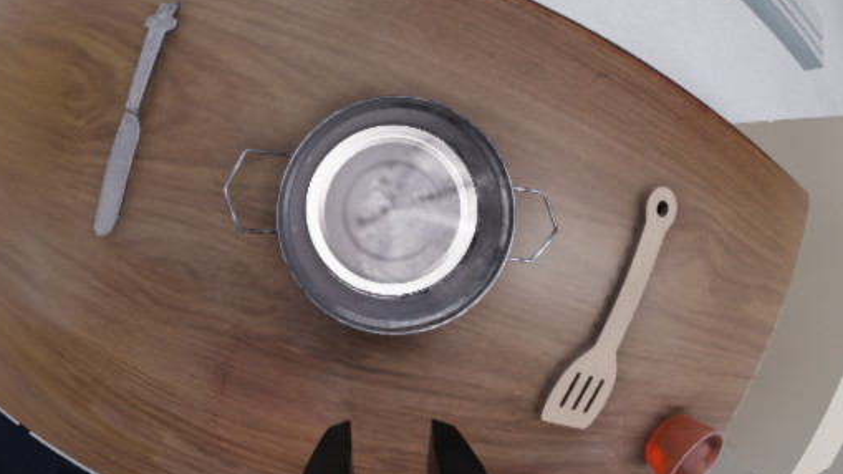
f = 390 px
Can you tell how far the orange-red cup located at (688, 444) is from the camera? ~0.170 metres
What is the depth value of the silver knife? ~0.175 metres
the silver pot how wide ~0.102 metres
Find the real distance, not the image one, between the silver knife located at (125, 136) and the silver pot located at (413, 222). ~0.156 metres
